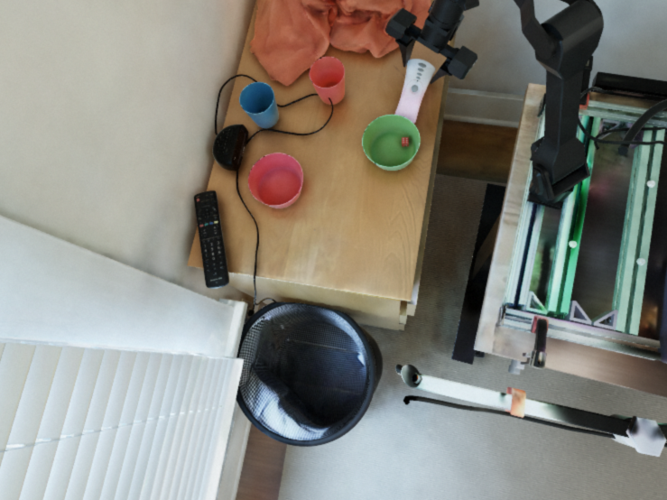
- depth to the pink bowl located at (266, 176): 106 centimetres
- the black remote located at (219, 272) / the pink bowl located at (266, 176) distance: 24 centimetres
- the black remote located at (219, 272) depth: 100 centimetres
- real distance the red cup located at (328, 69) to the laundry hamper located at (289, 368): 105 centimetres
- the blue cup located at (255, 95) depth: 107 centimetres
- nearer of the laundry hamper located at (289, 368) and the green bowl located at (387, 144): the green bowl
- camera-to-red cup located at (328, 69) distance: 106 centimetres
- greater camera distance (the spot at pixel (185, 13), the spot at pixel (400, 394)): the spot at pixel (400, 394)
